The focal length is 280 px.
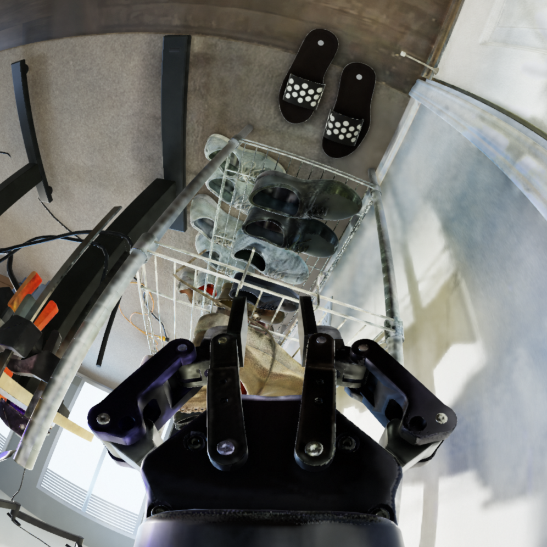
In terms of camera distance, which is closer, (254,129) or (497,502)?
(497,502)

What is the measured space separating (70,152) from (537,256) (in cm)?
139.1

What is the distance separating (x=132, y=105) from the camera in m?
0.74

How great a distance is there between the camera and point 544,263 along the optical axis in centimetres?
18.0

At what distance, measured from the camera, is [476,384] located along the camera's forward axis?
229mm

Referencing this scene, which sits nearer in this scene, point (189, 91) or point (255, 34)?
point (255, 34)

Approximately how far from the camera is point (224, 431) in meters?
0.08

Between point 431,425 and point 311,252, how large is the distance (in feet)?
2.32

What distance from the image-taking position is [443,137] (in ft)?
1.40

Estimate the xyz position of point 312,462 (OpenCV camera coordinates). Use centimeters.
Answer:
(1.1, 5.3, 6.8)

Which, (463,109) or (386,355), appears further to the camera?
(463,109)

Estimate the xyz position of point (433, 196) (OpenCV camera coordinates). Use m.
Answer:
(0.281, -0.135, 0.434)

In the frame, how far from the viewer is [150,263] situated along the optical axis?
1.29 m

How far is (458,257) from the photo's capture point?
0.33m

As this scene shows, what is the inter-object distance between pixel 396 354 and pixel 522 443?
217 mm

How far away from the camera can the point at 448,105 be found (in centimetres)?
39.2

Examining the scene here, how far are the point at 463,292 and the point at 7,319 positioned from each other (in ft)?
1.94
